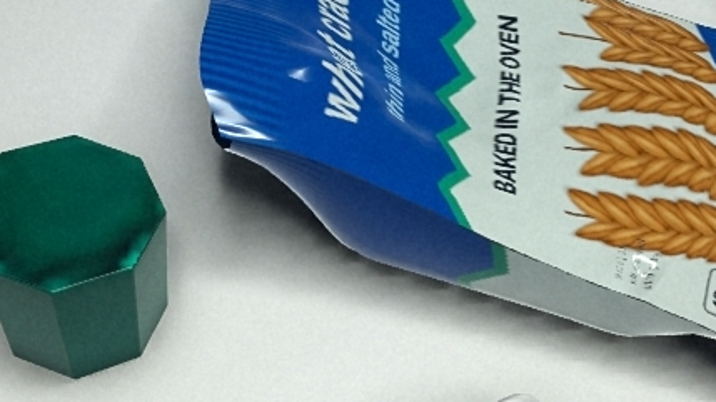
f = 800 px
Which one is farther, camera-wise: the spot at [468, 361] or the green block at [87, 292]? Tell me briefly.
I think the spot at [468, 361].
How far is the blue snack bag at [509, 104] from where the picture was taken? In cm, please. Tell me briefly.
22.1 cm from the camera.
I'm trying to figure out if the spot at [222, 114] or the spot at [192, 321] is closer to the camera. Which? Tell me briefly.
Closer: the spot at [222, 114]
Using depth, how far is the blue snack bag at [509, 104] from the green block at [87, 292]? In cm, please. Tell me briefly.
I get 12.3 cm.
How far does the spot at [394, 95] sit from the spot at [192, 321]? In cm, please. Tell me briefly.
7.4 cm
